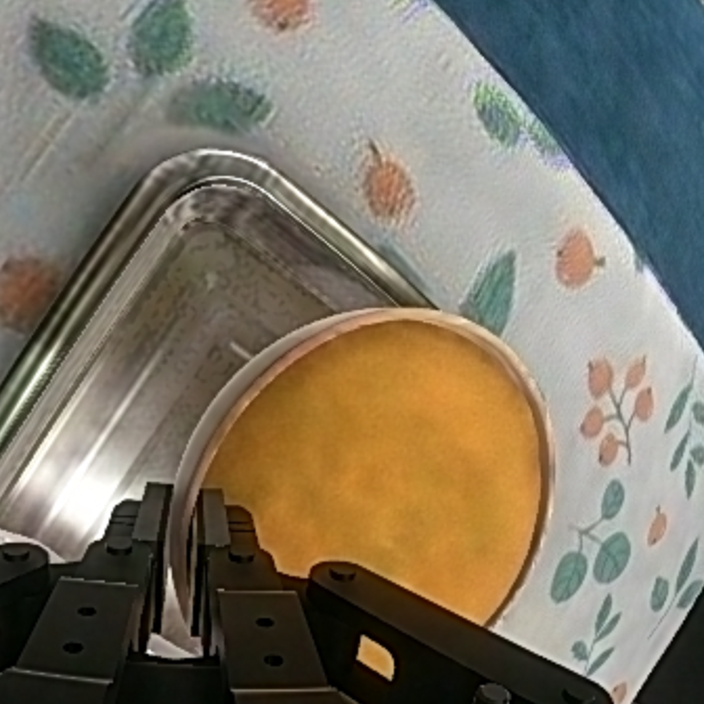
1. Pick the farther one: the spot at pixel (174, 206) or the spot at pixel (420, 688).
the spot at pixel (174, 206)
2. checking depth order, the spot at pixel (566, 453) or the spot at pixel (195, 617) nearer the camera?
the spot at pixel (195, 617)
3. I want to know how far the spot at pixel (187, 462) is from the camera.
14 cm
